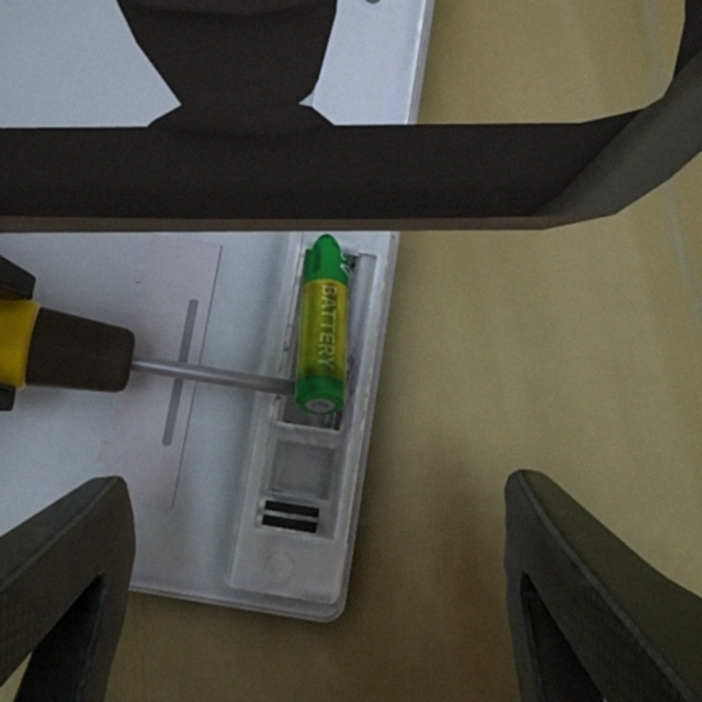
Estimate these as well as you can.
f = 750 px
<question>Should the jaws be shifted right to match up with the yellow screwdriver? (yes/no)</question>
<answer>no</answer>
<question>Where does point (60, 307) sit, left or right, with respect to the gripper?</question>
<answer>Going by the photo, left.</answer>
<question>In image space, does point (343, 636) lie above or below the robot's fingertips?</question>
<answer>Point (343, 636) appears below the robot's fingertips in the image.</answer>
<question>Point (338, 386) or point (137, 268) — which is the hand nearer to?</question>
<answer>My pick is point (338, 386).</answer>
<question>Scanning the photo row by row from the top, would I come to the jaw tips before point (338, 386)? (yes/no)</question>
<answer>No.</answer>
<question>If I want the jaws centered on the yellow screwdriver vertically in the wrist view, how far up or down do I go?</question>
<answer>0.8 cm up.</answer>
